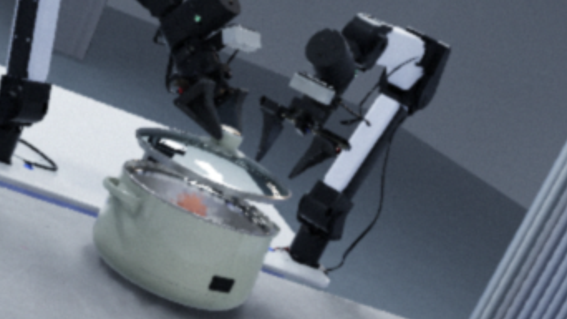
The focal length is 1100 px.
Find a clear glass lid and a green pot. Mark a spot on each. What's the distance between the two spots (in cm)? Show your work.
Clear glass lid: at (252, 178), depth ~ 148.6 cm
Green pot: at (174, 228), depth ~ 146.8 cm
Offset in the image plane ~ 12.6 cm
Depth offset = 148.6 - 146.8 = 1.8 cm
Straight-line distance = sqrt(offset in the image plane**2 + depth offset**2) = sqrt(12.6**2 + 1.8**2) = 12.7 cm
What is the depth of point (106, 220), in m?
1.535
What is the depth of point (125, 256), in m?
1.500
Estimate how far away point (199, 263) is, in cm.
147.9
